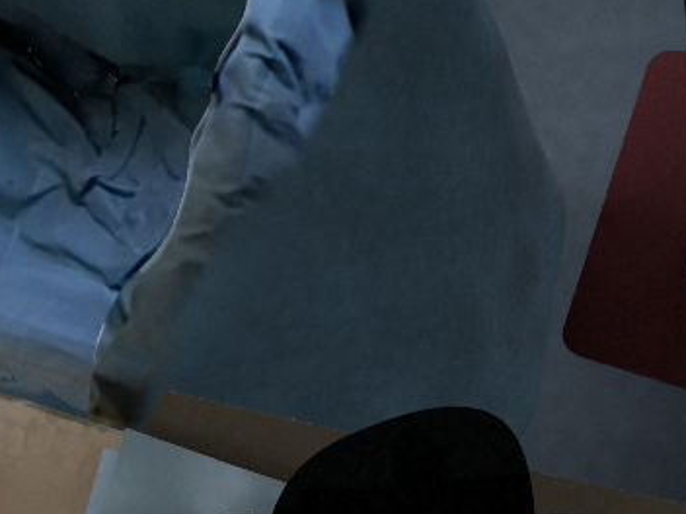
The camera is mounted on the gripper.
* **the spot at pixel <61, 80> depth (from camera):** 96.9 cm
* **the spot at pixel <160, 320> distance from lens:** 38.3 cm
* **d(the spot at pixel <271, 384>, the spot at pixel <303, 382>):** 3.7 cm
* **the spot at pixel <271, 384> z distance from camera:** 46.5 cm
